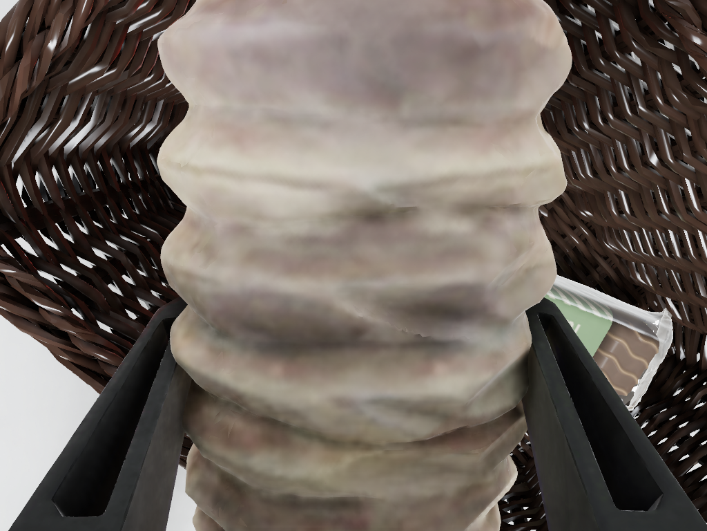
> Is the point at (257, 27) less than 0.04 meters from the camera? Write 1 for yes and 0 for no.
0
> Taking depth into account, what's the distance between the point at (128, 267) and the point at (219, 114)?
0.112 meters.
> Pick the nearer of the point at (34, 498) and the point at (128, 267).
The point at (34, 498).
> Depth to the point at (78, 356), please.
0.158 meters.
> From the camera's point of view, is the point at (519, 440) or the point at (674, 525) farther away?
The point at (519, 440).
